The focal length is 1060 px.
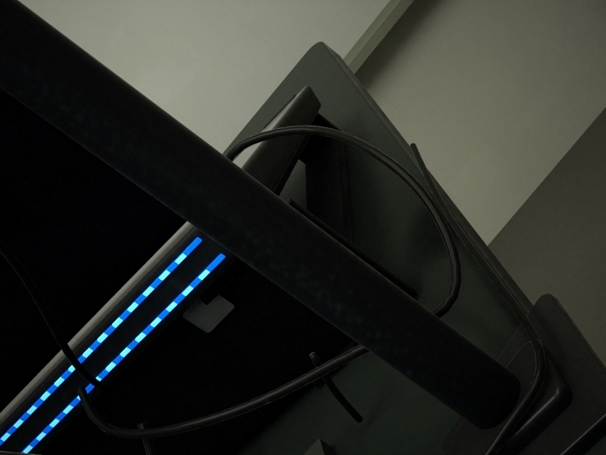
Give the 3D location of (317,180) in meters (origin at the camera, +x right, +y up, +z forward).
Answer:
(0.011, 0.036, 0.815)

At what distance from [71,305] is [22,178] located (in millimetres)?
107

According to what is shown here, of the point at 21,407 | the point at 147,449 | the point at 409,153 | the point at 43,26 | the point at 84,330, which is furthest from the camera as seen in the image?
the point at 409,153

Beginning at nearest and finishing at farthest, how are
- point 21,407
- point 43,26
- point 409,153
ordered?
point 43,26 → point 21,407 → point 409,153

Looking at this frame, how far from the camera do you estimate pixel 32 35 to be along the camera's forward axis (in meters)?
0.368

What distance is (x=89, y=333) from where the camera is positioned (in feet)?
1.984

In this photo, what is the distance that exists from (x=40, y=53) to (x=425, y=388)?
21.2 cm

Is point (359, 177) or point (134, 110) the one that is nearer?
point (134, 110)

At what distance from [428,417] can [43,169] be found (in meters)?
0.240

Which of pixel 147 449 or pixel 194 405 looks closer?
pixel 147 449

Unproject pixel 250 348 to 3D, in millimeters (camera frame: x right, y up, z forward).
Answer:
(-31, -71, 628)

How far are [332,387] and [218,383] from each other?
10.8 cm

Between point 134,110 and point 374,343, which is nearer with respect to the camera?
point 134,110

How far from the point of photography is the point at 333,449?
0.586 metres

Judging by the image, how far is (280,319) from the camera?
24.27 inches

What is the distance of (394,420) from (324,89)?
1.486ft

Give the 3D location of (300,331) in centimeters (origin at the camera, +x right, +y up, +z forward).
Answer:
(-0.2, -6.1, 62.1)

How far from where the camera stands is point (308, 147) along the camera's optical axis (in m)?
0.849

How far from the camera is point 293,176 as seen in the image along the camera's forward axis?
883mm

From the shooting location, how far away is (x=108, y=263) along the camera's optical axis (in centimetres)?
62.7

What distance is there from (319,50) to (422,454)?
580 millimetres

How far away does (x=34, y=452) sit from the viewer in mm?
652

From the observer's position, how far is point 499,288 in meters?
0.509
